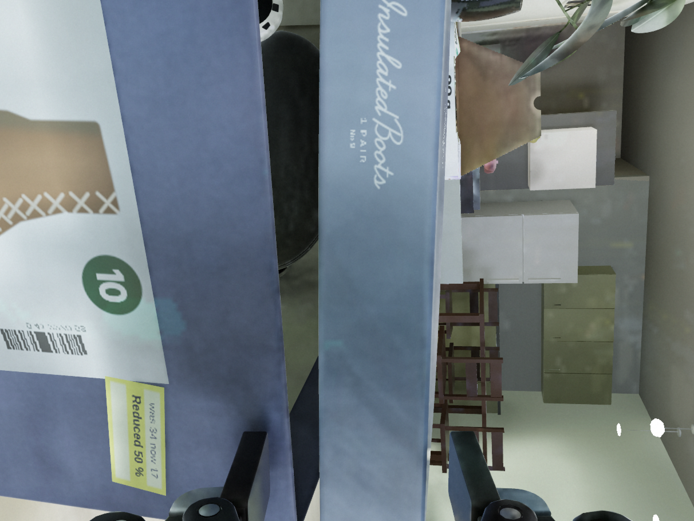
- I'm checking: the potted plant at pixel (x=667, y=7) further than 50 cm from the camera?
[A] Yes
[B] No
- A
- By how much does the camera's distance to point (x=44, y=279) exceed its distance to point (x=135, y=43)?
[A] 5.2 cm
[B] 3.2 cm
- B
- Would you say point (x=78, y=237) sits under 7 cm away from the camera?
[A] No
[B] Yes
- A
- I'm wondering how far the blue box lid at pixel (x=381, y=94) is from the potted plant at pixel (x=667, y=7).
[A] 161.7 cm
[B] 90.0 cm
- B
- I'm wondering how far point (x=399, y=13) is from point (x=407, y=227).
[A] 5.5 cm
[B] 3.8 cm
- A
